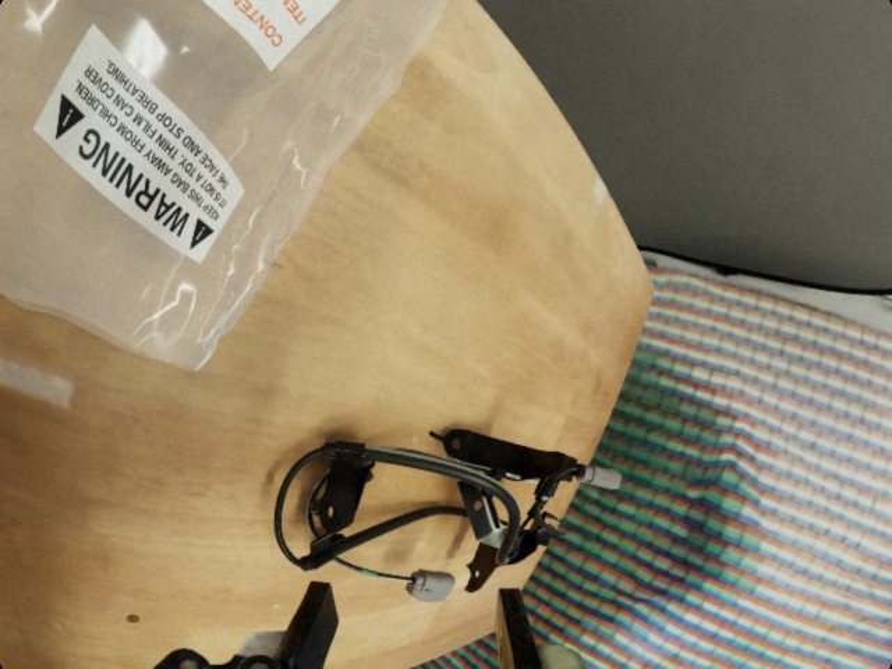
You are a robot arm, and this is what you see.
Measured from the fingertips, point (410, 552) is 197 millimetres away.
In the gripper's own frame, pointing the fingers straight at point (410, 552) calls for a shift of 19 millimetres left and 102 millimetres down.
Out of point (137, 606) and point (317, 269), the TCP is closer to point (317, 269).
